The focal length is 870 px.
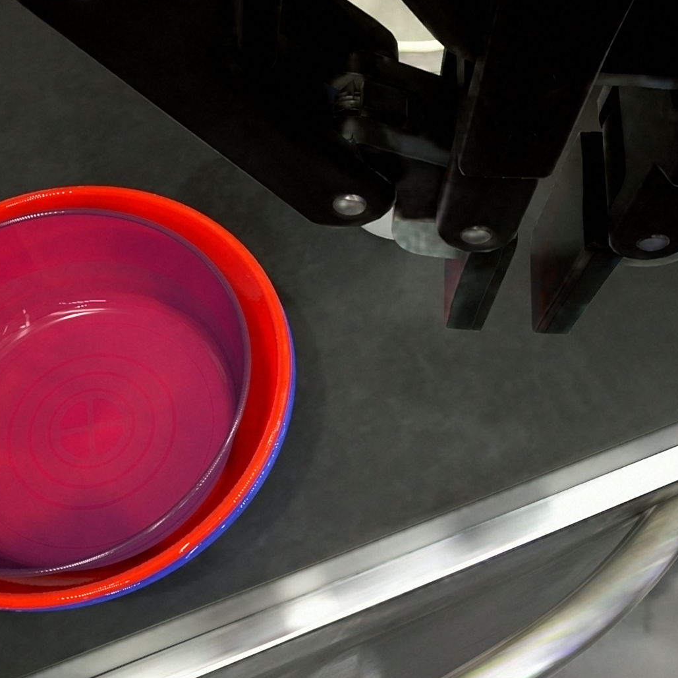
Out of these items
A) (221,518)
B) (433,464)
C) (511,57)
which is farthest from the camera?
(433,464)

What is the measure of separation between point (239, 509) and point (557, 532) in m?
0.148

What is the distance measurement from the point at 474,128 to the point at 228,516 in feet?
0.595

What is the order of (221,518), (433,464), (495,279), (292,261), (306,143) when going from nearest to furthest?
(306,143)
(495,279)
(221,518)
(433,464)
(292,261)

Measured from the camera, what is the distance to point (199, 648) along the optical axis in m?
0.321

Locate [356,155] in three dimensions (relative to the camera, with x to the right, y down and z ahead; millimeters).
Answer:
(2, -23, 112)

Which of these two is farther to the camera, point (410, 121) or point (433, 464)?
point (433, 464)

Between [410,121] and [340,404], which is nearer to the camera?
[410,121]

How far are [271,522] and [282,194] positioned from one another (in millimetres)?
200

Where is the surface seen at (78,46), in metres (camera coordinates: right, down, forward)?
(-0.026, -0.030, 0.090)

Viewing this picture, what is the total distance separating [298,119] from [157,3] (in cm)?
2.2

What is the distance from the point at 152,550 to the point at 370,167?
19.7 centimetres

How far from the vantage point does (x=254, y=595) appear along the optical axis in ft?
0.979

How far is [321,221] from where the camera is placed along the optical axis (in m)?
0.121

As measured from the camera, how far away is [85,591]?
236 millimetres

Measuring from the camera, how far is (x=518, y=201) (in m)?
0.113

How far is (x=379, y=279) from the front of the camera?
1.115ft

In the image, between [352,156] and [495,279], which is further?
[495,279]

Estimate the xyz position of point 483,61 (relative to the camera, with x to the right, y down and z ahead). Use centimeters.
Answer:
(1.4, -2.7, 8.5)

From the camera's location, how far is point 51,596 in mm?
236

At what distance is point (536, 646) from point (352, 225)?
28.1 centimetres

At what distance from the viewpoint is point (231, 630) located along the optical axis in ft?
1.059

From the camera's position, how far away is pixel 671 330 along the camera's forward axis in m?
0.325
